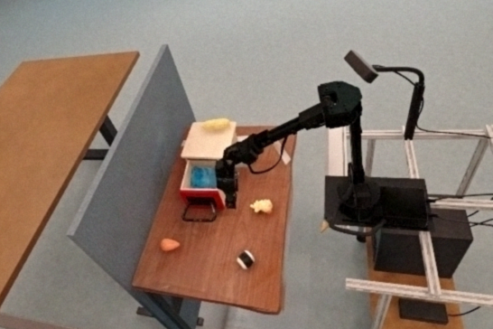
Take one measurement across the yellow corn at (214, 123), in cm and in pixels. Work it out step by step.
True size ≈ 9.3 cm
Edge pixels: (201, 125), (230, 122)
Apparent size = √((230 - 201)² + (125 - 122)²) = 29 px
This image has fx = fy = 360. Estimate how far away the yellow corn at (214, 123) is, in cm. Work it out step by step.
Depth = focal length · true size / apparent size = 360 · 9.3 / 29 = 115.4 cm
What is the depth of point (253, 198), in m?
1.069
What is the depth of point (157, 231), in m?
1.074
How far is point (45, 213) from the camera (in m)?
1.222
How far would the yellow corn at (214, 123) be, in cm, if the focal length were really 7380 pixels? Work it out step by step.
Depth = focal length · true size / apparent size = 7380 · 9.3 / 29 = 2366.7 cm
